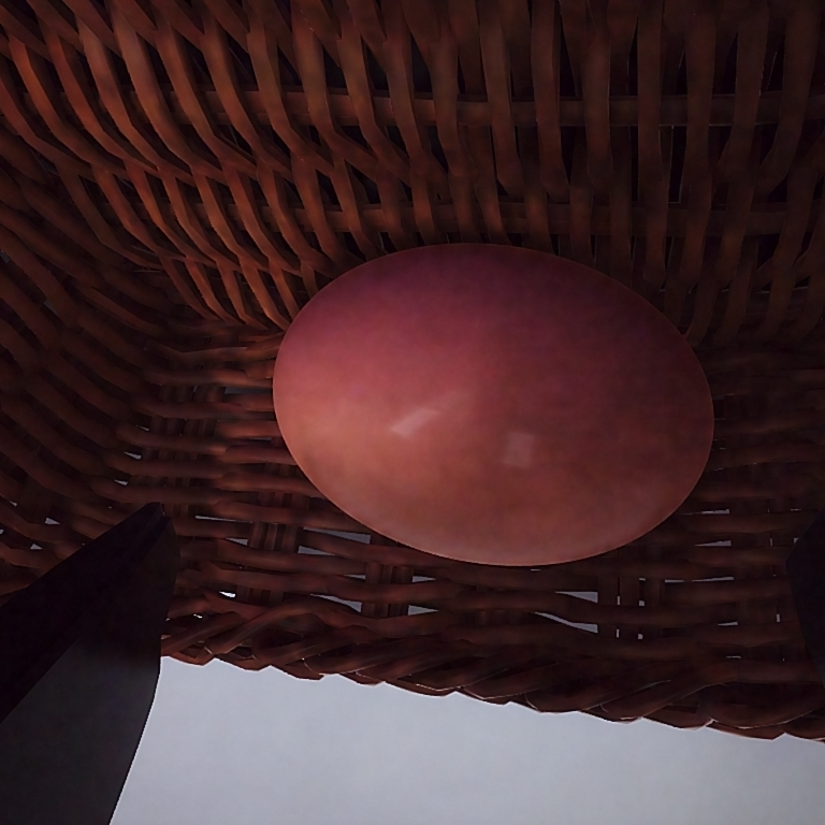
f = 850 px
The separation between the fingertips and the pink egg at [379, 386] measures nineteen millimetres.
Along the gripper's pointing direction, the spot at pixel [251, 741] lies ahead of the fingertips by one hundred twenty millimetres.
Measured at the fingertips, my distance to the spot at pixel [741, 688] is sixty-six millimetres.
The off-center distance of the spot at pixel [185, 429] from the gripper centerline is forty-nine millimetres to the left.
The lateral correction needed for the spot at pixel [251, 741] is to the left.
Along the tool axis, the spot at pixel [185, 429] sits beyond the tool tip by fifty-two millimetres.
